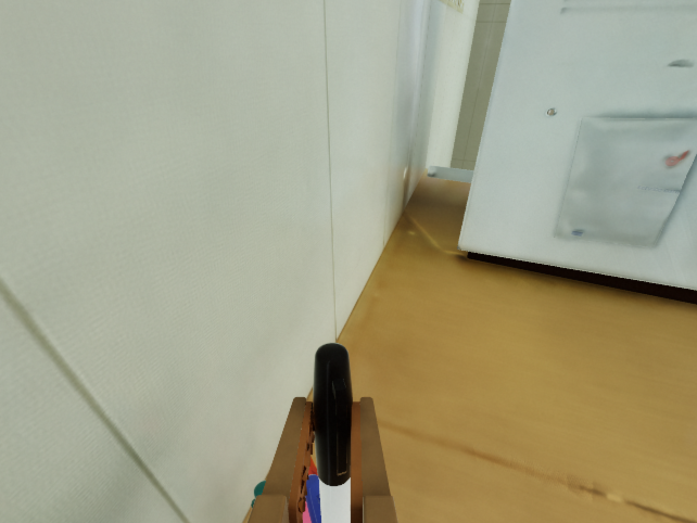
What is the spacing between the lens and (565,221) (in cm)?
50.3

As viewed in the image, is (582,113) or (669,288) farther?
(669,288)

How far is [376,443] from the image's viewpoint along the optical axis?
0.305 feet

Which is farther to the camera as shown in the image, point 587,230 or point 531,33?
point 587,230

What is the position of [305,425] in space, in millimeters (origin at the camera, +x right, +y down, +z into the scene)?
(-13, 51, 99)

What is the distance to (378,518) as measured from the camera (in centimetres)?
7.0

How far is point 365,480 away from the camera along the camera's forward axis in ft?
0.271

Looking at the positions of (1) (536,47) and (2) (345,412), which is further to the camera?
(1) (536,47)

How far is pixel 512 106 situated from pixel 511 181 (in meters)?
0.104

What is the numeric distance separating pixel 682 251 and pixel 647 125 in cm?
19.6

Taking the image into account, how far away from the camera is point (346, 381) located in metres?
0.101

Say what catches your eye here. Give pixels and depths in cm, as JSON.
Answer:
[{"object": "black cap", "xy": [338, 375], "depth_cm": 9.8}]

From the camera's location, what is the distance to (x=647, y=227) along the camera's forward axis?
1.519 ft

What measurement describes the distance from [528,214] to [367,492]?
53.7cm

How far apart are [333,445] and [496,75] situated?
0.502 meters

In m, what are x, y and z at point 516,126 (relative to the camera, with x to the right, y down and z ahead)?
(0.235, -0.186, 0.469)

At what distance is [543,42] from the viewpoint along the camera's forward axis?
41.6 centimetres

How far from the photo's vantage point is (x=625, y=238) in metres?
0.482
